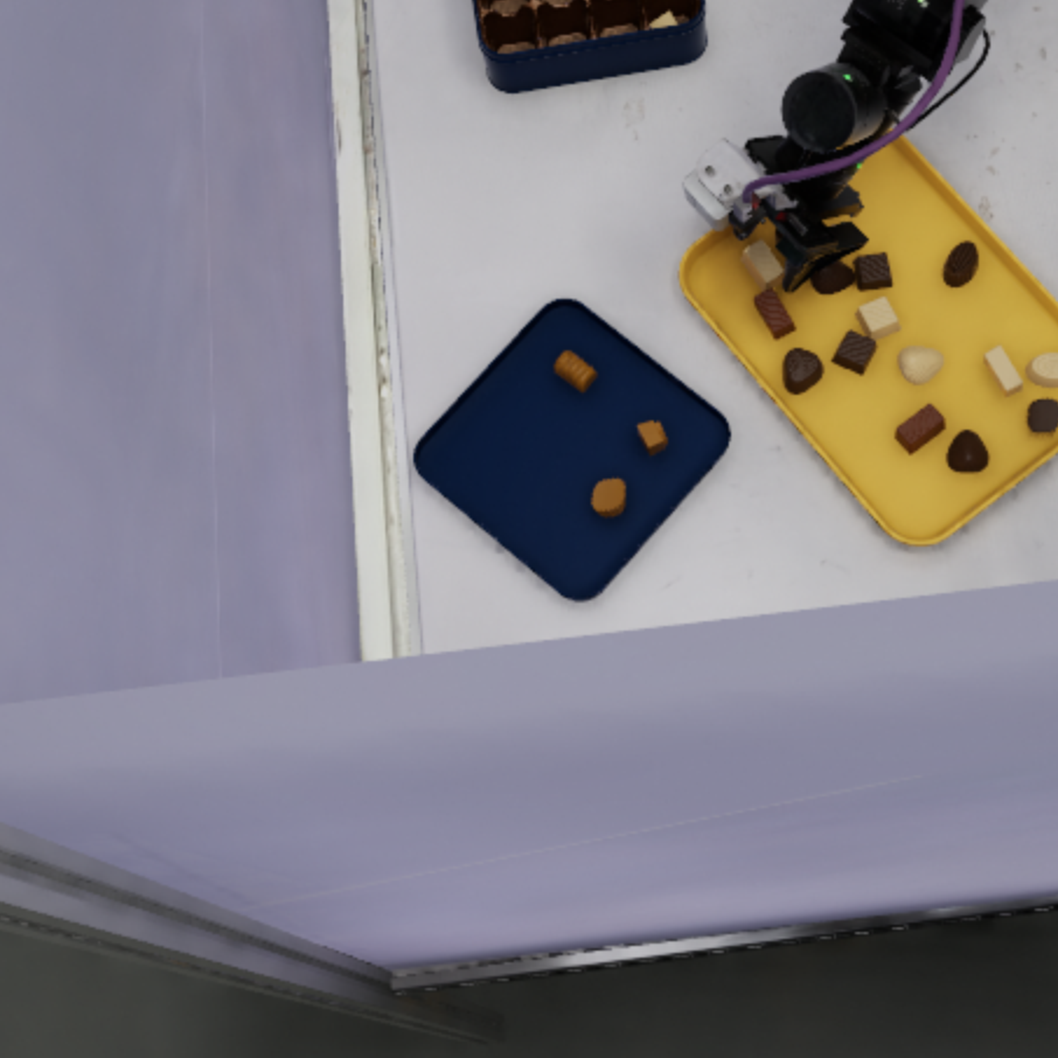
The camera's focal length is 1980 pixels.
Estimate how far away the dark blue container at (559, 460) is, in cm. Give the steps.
Physical size: about 18.8 cm
Opposite edges: (492, 536), (651, 357)
Size in the image = sqrt((651 - 492)^2 + (536 - 357)^2) = 239 px
Depth = focal length * physical size / size in the image = 1980 * 18.8 / 239 = 155.7 cm
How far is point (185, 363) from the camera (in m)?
1.084
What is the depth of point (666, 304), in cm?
156.8
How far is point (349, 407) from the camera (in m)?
1.578
